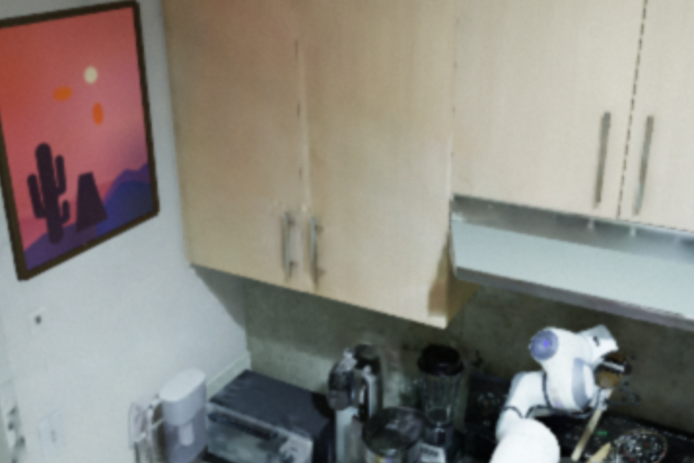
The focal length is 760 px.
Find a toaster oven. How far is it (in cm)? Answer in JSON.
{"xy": [251, 427], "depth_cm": 227.1}
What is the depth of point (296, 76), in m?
1.994
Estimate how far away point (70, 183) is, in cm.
196.4
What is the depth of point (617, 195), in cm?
165.1
